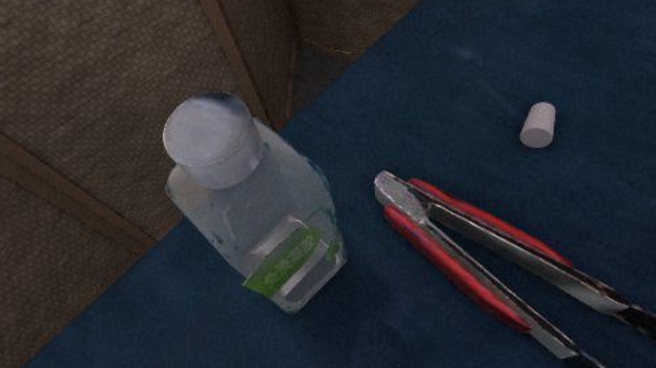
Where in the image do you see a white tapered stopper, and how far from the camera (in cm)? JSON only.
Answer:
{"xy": [538, 121], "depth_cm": 26.9}

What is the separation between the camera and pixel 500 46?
332 mm

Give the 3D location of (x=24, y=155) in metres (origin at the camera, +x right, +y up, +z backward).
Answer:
(-0.545, 0.051, -0.685)

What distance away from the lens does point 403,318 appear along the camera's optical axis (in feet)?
0.77

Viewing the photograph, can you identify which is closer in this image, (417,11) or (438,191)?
(438,191)

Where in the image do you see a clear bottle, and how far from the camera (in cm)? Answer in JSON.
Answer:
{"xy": [295, 215], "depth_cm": 16.1}

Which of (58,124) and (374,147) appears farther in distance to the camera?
(58,124)

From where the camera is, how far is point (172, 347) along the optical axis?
9.66 inches

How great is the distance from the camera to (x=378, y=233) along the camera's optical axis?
26.5 cm

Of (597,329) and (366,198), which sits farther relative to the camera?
(366,198)

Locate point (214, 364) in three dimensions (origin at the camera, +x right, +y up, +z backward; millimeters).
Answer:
(-71, -114, -236)

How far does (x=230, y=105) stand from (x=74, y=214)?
855 mm

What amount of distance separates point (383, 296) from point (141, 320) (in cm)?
16.5

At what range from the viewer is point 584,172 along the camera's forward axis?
266mm

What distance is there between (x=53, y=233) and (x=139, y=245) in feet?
0.82

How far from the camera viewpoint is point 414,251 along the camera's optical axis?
25.5cm

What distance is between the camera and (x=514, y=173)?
27.3cm

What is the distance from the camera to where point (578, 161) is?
0.27 meters

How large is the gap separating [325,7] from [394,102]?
1.01 m
